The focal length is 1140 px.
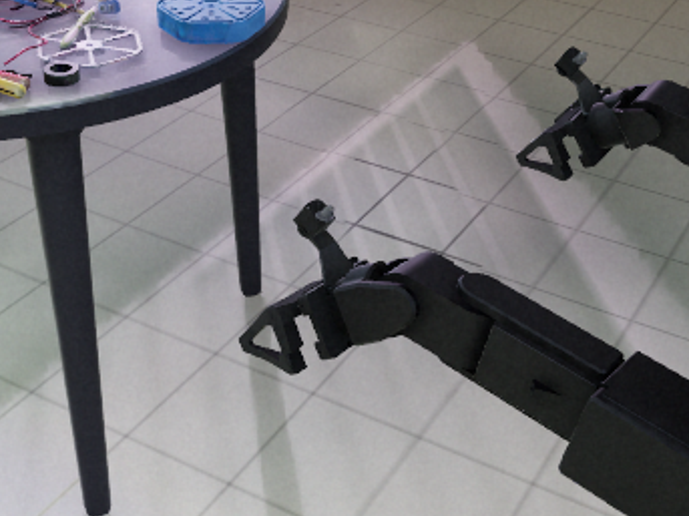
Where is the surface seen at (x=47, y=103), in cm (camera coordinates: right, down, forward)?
(-36.3, -18.9, 137.8)

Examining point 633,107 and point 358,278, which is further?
point 633,107

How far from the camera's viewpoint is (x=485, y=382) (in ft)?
3.186

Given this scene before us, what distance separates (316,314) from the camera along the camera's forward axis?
3.385ft

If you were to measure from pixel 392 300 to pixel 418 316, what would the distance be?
27mm

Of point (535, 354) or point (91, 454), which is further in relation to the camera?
point (91, 454)

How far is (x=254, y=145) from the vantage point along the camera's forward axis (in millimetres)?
2097

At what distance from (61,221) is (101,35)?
270 mm

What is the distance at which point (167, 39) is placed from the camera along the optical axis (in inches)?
61.24

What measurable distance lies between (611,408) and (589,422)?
0.90 inches

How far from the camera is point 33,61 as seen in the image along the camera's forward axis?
147.8cm

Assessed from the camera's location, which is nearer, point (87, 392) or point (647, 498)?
point (647, 498)

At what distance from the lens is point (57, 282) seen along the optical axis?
154.6 cm

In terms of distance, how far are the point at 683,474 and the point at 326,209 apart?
387 mm

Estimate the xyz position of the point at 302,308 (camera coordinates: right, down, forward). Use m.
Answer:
(-0.038, 0.046, 1.034)

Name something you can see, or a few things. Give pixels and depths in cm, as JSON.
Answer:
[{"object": "blue octagonal power strip", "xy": [179, 9], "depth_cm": 156.4}, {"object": "black tape roll", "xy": [65, 69], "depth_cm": 144.1}]

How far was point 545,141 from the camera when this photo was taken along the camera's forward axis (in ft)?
4.549

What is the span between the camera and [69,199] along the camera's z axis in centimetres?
148.6
